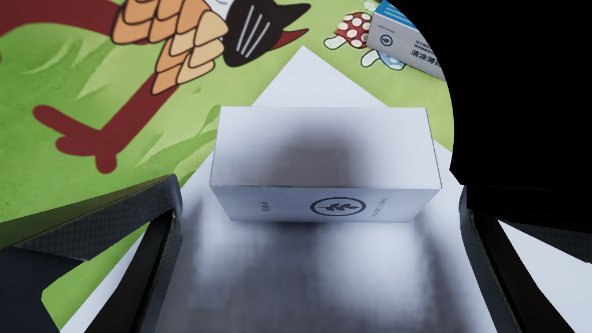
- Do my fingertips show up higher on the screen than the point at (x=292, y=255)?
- Yes.
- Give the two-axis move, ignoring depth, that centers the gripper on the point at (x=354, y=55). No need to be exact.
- 1 in right and 1 in up should do it.
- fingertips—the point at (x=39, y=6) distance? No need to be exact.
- 7 in away.
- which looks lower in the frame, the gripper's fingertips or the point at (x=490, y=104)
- The gripper's fingertips are lower in the frame.
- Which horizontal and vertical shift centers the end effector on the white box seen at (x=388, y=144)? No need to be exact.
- Just 1 in right and 0 in up.
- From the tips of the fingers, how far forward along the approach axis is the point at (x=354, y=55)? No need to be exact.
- The point at (x=354, y=55) is 5 in ahead.
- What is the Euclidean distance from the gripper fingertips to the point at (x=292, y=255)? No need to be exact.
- Around 2 in to the point at (x=292, y=255).
